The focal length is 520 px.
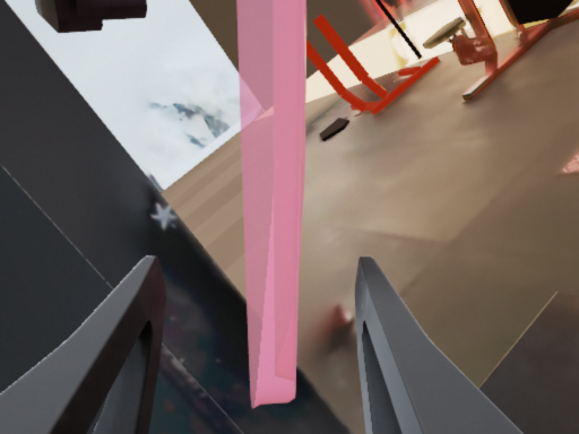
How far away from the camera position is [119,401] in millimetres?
112

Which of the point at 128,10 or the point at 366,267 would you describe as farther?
the point at 128,10

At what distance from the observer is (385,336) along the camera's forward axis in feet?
0.308

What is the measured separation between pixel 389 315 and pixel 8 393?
65 mm

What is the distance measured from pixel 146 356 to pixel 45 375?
0.112 feet

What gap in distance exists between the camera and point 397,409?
8.7 cm

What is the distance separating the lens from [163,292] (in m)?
0.128

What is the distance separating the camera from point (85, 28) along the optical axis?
0.165 m

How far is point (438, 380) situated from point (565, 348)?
1.676ft

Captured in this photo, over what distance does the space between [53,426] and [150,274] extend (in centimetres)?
4.6

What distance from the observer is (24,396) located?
7.9 centimetres

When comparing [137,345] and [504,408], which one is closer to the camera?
[137,345]

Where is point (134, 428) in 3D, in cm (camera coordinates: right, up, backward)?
(-3.3, -4.5, -10.9)

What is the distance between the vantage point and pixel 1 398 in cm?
7.8

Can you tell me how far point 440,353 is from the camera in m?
0.088

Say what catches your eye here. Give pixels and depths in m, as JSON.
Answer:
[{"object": "pink box lid", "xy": [270, 234], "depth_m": 0.146}]

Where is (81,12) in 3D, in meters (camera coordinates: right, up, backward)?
(-0.064, 0.063, -0.160)

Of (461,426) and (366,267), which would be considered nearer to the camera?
(461,426)
